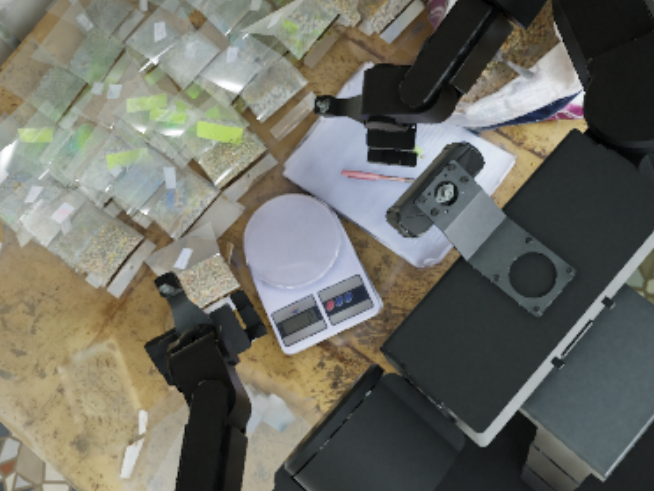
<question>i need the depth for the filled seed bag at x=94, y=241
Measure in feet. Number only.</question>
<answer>5.0</answer>
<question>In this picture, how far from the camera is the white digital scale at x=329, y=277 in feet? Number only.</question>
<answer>4.8</answer>
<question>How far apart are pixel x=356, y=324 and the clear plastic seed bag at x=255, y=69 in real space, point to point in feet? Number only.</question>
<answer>1.5</answer>
